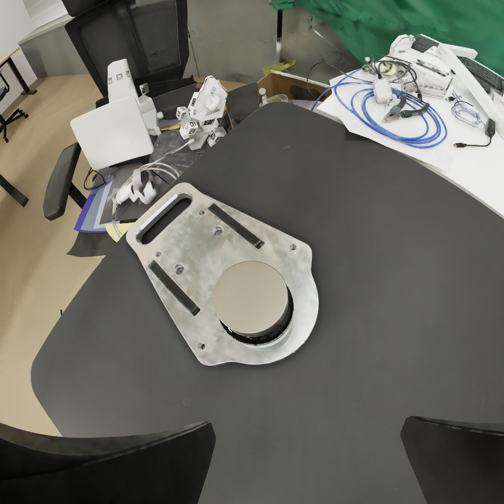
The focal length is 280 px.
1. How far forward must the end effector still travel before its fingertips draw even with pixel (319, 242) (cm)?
28.9 cm
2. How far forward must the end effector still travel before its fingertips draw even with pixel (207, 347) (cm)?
18.0 cm
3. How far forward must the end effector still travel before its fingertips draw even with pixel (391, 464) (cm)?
10.0 cm
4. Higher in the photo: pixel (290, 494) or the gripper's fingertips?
The gripper's fingertips
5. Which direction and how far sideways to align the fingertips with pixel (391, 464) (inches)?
Right 4.3 in
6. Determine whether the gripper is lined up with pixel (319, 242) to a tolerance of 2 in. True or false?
True
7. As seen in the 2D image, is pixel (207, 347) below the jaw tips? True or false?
False
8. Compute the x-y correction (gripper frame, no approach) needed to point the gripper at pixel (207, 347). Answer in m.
Left 0.102 m / down 0.093 m
